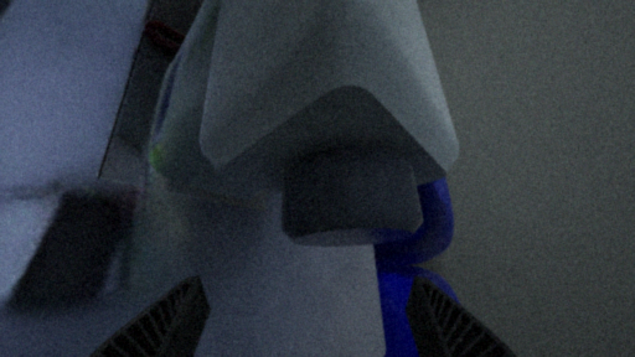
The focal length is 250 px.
[request] i need the depth for the red thread snips at (x=156, y=29)
No need to be exact.
[reply] 27 cm, roughly.
[request] Depth to the spot at pixel (x=159, y=134), please. No need to be exact.
[reply] I'd estimate 22 cm.
[request] Give me the depth of the sewing machine hand wheel at (x=376, y=186). No need to be exact.
[reply] About 11 cm from the camera.
[request] What is the distance between the camera and the spot at pixel (x=57, y=148)? No need to be exact.
[reply] Roughly 19 cm from the viewpoint.
[request] How far away from the viewer does the spot at pixel (x=13, y=91) sit? No need to be exact.
[reply] It's about 18 cm away.
